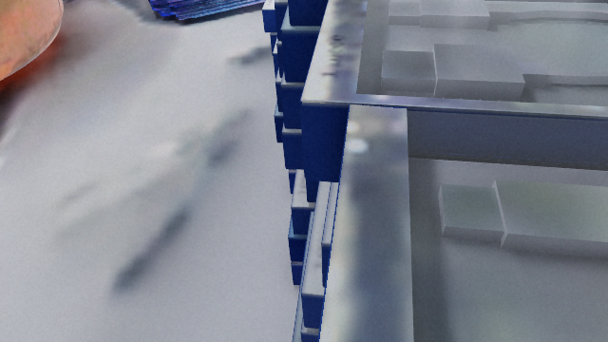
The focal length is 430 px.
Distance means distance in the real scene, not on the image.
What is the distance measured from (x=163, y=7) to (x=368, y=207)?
0.52 meters

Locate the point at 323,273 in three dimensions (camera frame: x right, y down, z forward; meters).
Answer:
(0.005, 0.028, 0.118)

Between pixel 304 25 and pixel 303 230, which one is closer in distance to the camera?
pixel 304 25

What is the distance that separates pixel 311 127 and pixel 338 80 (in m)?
0.01

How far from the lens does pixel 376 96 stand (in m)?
0.08

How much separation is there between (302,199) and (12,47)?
0.34 meters

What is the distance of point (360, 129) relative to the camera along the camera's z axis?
73 mm

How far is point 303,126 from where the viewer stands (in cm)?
8.5

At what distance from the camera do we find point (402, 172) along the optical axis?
65 millimetres

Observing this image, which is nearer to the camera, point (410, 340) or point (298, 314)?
point (410, 340)

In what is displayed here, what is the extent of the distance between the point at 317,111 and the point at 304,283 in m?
0.06

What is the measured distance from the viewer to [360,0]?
11.1cm

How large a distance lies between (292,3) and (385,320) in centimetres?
12.0

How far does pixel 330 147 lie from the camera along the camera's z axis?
87mm

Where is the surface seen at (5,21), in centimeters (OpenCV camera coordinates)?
(-25.6, -12.8, 37.1)

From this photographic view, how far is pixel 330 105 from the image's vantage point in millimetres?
80

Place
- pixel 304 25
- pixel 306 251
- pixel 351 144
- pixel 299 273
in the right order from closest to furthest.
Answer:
pixel 351 144, pixel 304 25, pixel 306 251, pixel 299 273

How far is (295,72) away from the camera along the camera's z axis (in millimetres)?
159

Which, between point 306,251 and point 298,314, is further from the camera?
point 306,251

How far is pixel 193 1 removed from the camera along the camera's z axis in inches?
19.72

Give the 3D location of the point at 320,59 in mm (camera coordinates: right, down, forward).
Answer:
(3, -23, 91)

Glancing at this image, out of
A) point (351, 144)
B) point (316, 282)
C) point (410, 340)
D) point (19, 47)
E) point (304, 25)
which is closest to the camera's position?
point (410, 340)
